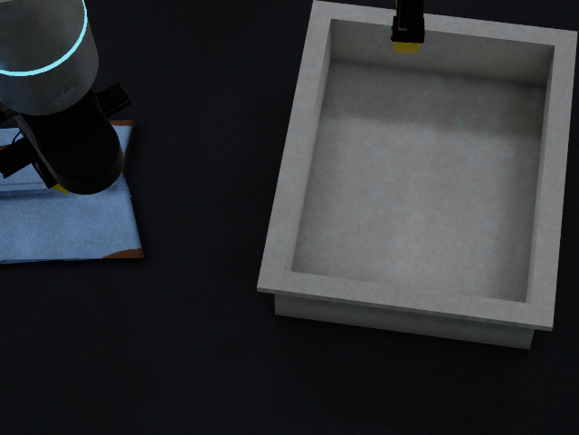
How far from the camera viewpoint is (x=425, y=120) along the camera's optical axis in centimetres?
172.5

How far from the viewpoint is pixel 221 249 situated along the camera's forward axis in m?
1.646

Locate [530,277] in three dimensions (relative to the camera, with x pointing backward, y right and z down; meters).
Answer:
(-1.583, 0.233, 0.058)

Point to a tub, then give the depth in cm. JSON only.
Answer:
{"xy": [358, 236], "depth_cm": 164.8}

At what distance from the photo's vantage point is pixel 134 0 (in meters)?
1.821

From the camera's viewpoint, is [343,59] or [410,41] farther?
[343,59]

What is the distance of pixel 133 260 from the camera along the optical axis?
164.0 cm

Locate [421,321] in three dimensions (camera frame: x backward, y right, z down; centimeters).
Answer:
(-157.0, 12.6, 9.9)

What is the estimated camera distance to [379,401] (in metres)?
1.555

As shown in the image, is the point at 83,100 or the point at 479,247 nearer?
the point at 83,100

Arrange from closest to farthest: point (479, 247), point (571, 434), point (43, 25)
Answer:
point (43, 25)
point (571, 434)
point (479, 247)

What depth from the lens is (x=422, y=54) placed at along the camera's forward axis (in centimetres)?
173.5

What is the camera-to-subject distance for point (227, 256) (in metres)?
1.642

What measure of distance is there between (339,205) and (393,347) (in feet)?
0.553

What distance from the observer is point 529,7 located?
1.811 metres

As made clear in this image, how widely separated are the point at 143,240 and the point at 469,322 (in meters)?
0.341

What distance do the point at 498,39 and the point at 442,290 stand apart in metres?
0.276

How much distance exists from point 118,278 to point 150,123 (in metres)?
0.190
